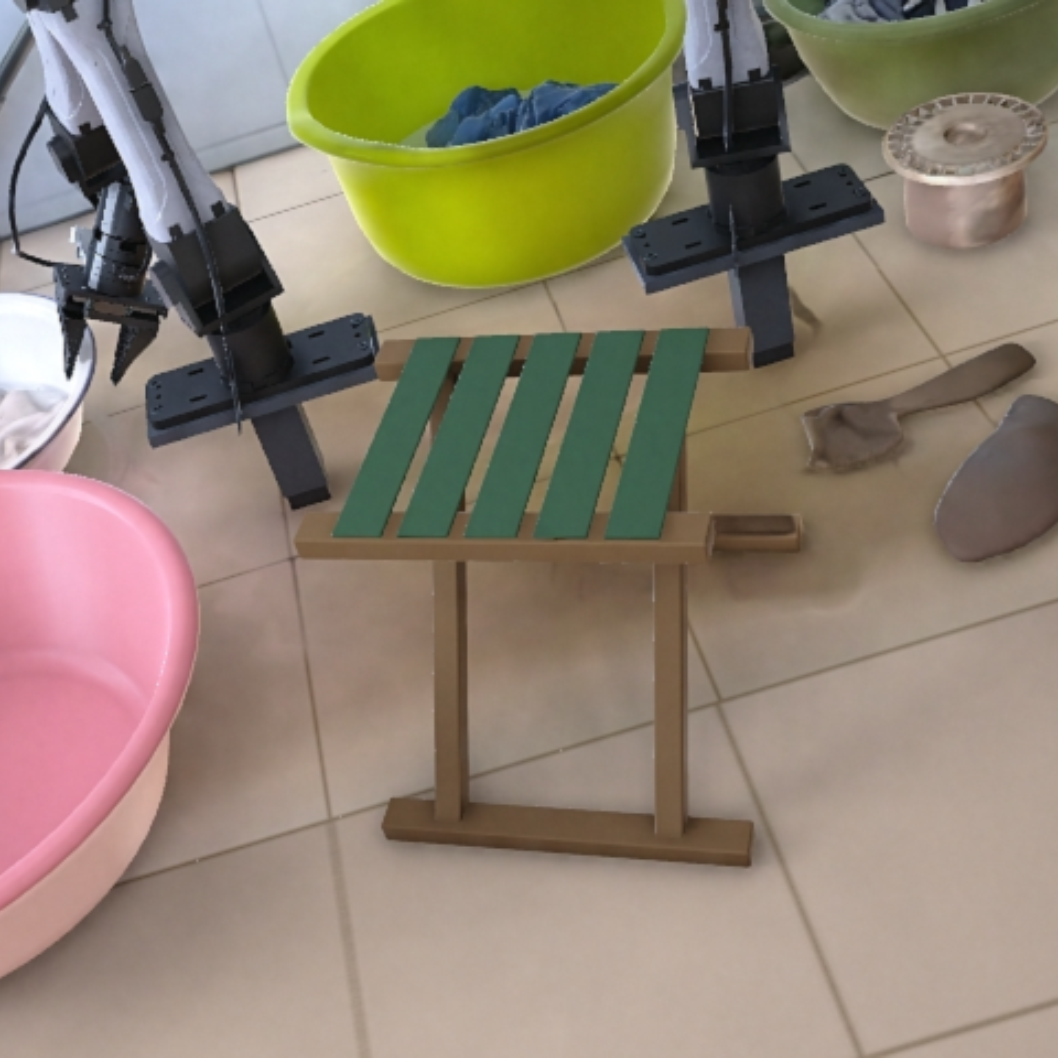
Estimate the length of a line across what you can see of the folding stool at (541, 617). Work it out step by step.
Real span ≈ 36.0 cm
Edge pixels: (524, 850), (563, 333)
Apparent span = √((563 − 524)² + (850 − 333)²) = 518 px
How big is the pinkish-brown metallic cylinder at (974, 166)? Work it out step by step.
Real span ≈ 13.5 cm
Edge pixels: (903, 191), (1046, 143)
Apparent span = √((1046 − 903)² + (191 − 143)²) = 151 px
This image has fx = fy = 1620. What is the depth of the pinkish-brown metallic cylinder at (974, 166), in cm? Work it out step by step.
Depth = focal length × real span ÷ apparent span = 1620 × 13.5 ÷ 151 = 144.8 cm
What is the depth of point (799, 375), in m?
1.449
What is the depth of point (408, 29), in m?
1.798
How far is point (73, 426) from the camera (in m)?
1.537
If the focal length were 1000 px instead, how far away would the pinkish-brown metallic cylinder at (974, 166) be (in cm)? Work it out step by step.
Depth = focal length × real span ÷ apparent span = 1000 × 13.5 ÷ 151 = 89.4 cm
